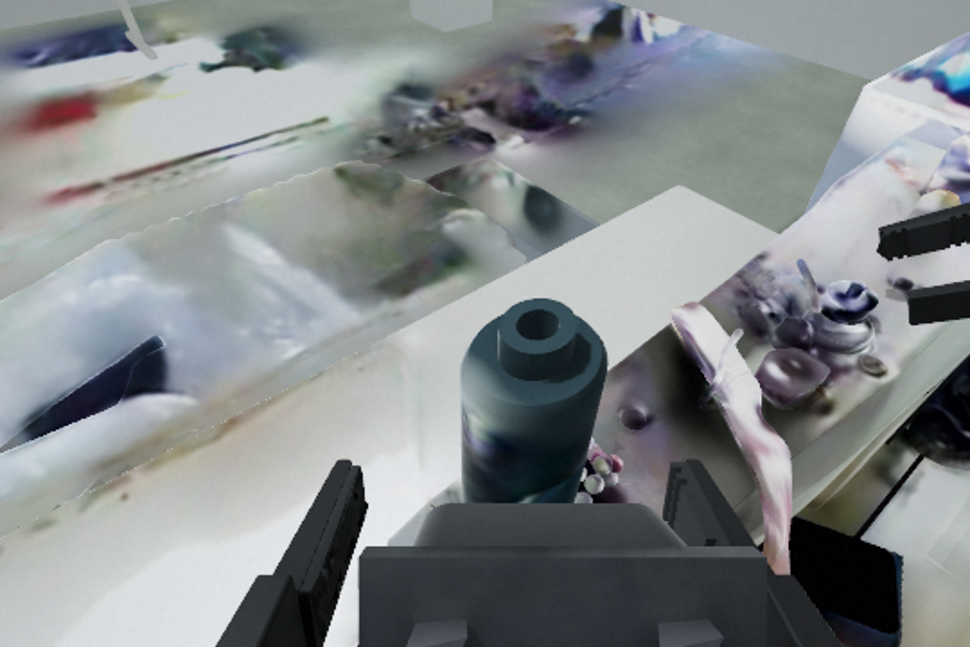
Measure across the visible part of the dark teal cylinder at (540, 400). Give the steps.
True span ≈ 3.5 cm
Edge pixels: (459, 403), (599, 399)
Span in the image = √((599 - 459)² + (403 - 399)²) = 140 px
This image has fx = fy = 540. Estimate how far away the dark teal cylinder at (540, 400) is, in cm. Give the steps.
Depth = focal length · true span / span in the image = 540 · 3.5 / 140 = 13.5 cm
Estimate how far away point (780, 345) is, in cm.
24.7
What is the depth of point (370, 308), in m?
0.72
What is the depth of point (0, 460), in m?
0.56
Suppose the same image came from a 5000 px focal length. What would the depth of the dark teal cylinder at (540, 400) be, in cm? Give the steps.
Depth = focal length · true span / span in the image = 5000 · 3.5 / 140 = 125.0 cm
